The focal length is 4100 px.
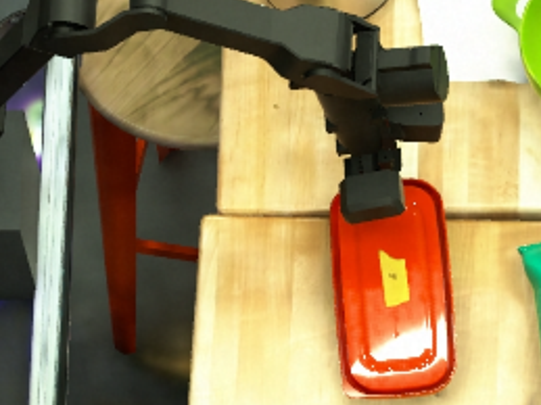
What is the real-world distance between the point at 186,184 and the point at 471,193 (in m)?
1.152

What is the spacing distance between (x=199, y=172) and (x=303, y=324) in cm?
118.7

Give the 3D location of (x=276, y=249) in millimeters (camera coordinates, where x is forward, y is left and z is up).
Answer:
(4180, -6, -48)

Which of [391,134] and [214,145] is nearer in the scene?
[391,134]

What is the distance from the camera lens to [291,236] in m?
4.186

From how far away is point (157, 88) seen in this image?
4.629m

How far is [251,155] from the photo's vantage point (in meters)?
4.231

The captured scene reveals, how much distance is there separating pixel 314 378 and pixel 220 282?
5.73 inches

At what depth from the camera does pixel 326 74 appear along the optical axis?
3937 millimetres

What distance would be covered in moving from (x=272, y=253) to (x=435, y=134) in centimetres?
23.1

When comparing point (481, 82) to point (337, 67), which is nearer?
point (337, 67)

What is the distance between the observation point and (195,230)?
207.56 inches

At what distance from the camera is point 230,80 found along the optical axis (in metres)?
4.272

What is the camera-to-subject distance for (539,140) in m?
4.216

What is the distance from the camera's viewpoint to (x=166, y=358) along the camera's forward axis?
5193 mm

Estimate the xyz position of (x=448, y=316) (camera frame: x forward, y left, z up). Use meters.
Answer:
(4.107, -0.178, -0.114)

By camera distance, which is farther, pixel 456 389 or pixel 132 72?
pixel 132 72
